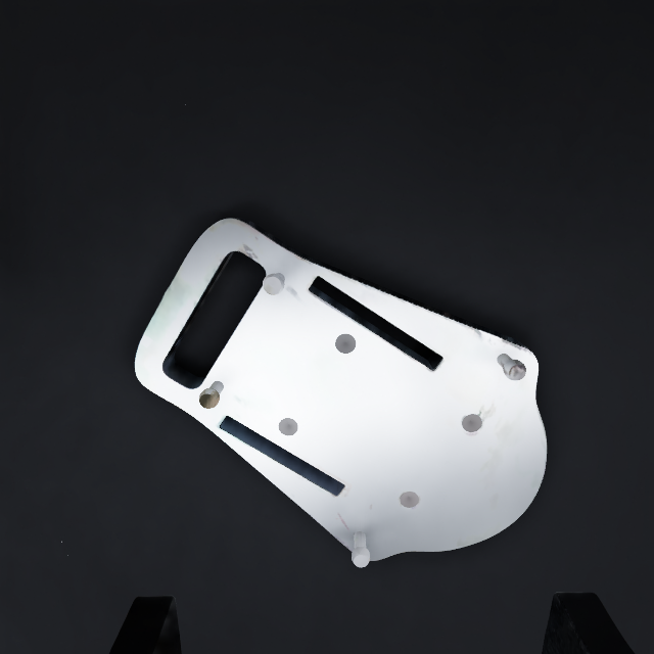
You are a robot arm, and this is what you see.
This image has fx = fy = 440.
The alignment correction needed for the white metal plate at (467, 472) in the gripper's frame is 8.8 centimeters right and 9.2 centimeters down.
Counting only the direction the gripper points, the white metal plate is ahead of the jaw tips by 18.8 centimeters.
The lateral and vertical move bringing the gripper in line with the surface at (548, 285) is 13.6 centimeters right and 3.2 centimeters up.
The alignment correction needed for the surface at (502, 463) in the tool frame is 11.0 centimeters right and 8.5 centimeters down.
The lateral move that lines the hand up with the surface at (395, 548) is 4.2 centimeters right.
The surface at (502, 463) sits 23.4 centimeters from the gripper's fingertips.
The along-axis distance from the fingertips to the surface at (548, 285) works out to 20.9 centimeters.
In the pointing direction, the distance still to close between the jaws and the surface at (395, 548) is 18.9 centimeters.
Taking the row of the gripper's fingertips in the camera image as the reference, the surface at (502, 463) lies above it.
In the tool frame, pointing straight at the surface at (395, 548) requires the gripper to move down.
